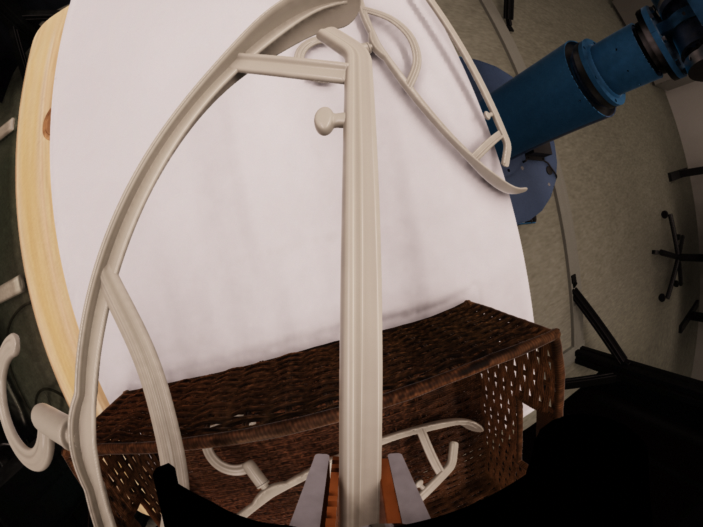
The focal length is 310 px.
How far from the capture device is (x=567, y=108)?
1.319 feet

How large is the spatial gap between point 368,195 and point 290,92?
0.792 feet

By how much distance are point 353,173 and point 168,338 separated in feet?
0.845

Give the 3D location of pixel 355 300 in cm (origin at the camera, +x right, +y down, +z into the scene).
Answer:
(0.1, 0.9, 7.3)

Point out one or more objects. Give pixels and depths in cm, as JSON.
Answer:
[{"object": "plastic hanger", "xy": [366, 477], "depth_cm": 6.1}]

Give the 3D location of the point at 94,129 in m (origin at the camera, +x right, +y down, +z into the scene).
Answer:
(-0.274, -0.142, 0.221)

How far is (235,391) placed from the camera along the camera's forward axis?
203mm

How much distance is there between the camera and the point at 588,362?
3.449ft

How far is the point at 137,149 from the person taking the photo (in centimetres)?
23.4

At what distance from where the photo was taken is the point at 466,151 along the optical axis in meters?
0.275

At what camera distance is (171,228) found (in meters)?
0.245

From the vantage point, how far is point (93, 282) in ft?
0.246

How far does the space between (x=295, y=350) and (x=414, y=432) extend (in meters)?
0.144

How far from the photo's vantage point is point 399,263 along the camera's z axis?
0.286m

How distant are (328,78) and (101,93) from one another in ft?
1.043

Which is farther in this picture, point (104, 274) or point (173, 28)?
point (173, 28)

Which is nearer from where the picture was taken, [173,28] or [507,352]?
[507,352]

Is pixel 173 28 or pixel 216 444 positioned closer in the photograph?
pixel 216 444
